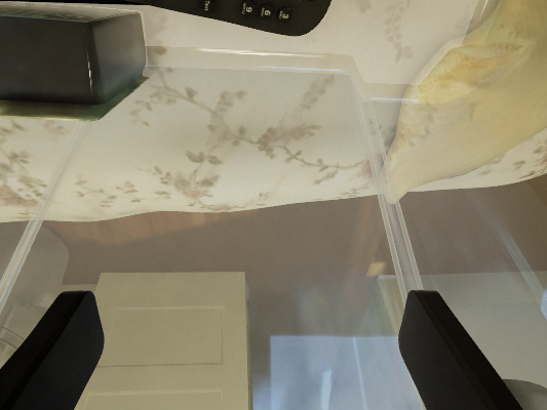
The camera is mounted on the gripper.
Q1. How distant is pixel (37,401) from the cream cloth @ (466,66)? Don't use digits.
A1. twenty-eight centimetres

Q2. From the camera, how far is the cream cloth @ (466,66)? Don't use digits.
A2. twenty-four centimetres

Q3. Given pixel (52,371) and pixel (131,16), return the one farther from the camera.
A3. pixel (131,16)

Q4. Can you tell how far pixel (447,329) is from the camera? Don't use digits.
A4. eight centimetres

